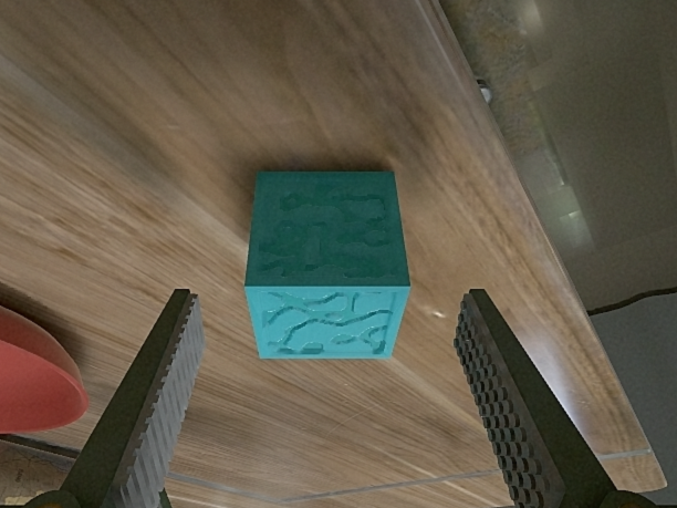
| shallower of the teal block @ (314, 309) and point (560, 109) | The teal block @ (314, 309) |
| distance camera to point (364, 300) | 6in |
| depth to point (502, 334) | 5in |
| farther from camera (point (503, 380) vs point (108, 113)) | Point (108, 113) |
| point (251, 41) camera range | 5in |
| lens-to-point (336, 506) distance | 28in |
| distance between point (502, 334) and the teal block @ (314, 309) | 2in |
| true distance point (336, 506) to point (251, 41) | 28in |
